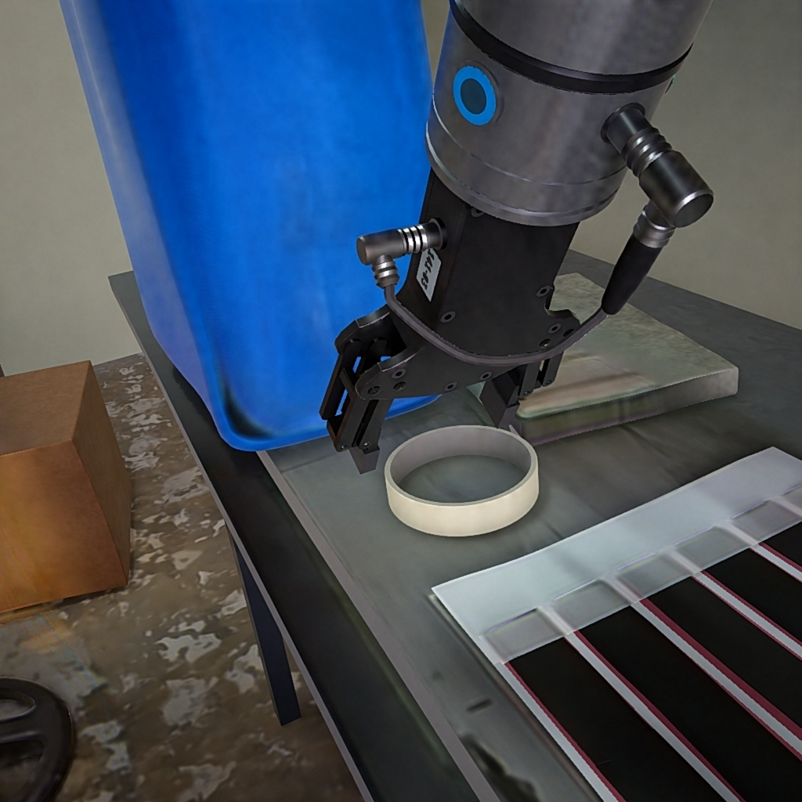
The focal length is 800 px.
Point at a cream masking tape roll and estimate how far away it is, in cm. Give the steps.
Pixel: (452, 522)
Edge pixels: (386, 488), (537, 473)
Size in the image = sqrt((537 - 386)^2 + (488 - 473)^2) = 152 px
Actual size: about 8.0 cm
Depth = focal length * actual size / size in the image = 800 * 8.0 / 152 = 42.1 cm
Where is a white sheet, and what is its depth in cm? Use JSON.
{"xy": [665, 557], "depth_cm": 36.7}
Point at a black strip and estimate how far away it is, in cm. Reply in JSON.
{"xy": [746, 660], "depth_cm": 30.9}
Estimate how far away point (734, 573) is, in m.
0.353
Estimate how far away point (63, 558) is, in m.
1.632
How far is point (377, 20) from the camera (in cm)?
41.1
